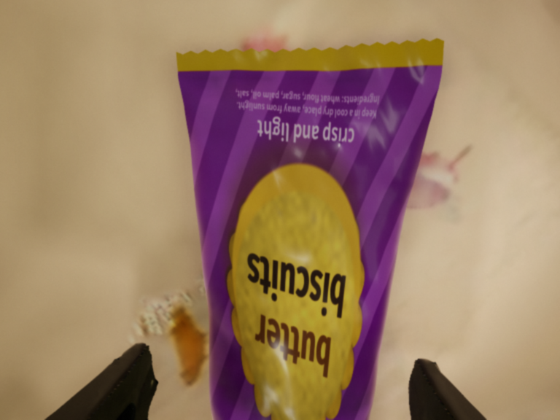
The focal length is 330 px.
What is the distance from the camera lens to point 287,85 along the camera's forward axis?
0.099 metres

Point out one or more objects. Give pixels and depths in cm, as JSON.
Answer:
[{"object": "purple biscuit bag", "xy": [289, 277], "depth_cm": 9.9}]

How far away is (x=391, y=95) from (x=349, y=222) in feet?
0.127

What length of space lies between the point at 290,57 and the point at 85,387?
0.101m

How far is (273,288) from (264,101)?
55mm

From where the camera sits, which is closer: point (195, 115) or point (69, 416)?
point (69, 416)

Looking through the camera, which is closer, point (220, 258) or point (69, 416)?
point (69, 416)

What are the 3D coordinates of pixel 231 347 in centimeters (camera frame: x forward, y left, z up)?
(10.6, 1.6, -4.4)

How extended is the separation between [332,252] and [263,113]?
0.045 metres

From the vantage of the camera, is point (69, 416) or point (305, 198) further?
point (305, 198)

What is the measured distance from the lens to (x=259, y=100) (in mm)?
97

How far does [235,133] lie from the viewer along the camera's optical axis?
0.319 feet

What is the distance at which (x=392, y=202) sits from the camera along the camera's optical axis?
0.333ft

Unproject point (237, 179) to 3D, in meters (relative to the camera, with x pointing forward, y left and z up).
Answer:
(0.097, 0.013, 0.009)

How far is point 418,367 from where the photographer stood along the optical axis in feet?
0.290

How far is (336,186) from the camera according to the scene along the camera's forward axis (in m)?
0.098

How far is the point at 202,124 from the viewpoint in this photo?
102mm

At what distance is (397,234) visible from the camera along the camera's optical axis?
105 millimetres
